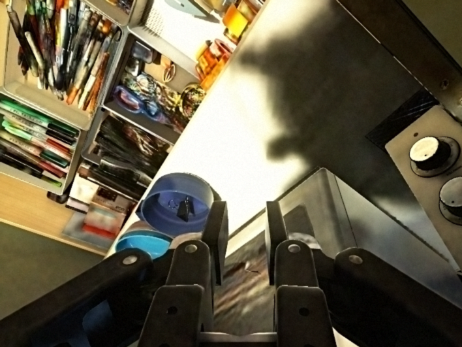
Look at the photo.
Is the spot at pixel (334, 149) sitting left or right of the fingertips?
right
The spot at pixel (292, 17) is the target. How far do I shift sideways and vertically to align? In inches, please.
right 1.7, up 4.8
From the tips of the fingers, how far forward along the approach axis is the spot at pixel (228, 192)? In inches, please. Leave out the unit.
10.9
You're trying to reach the spot at pixel (228, 192). Move left or right?
left
Looking down the gripper's axis, how far ahead of the tips is the spot at pixel (292, 17)? In inches, please. Leave out the unit.
7.5
